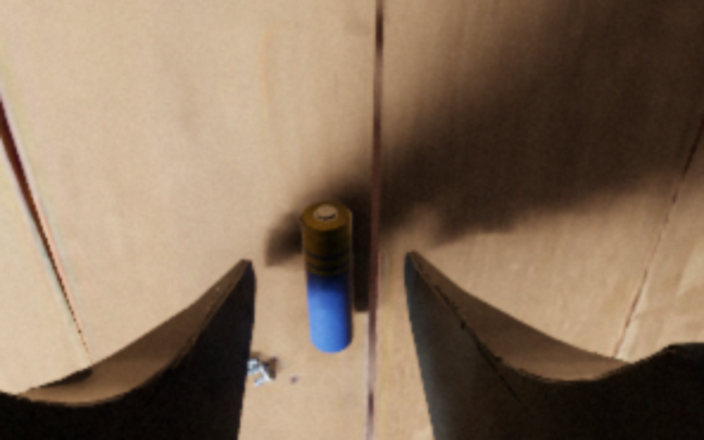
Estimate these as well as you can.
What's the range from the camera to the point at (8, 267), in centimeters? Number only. 15.1
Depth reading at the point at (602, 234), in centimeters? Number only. 17.1
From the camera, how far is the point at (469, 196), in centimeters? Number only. 15.5
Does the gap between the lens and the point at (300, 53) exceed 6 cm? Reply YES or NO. YES
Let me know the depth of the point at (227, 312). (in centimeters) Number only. 11.9
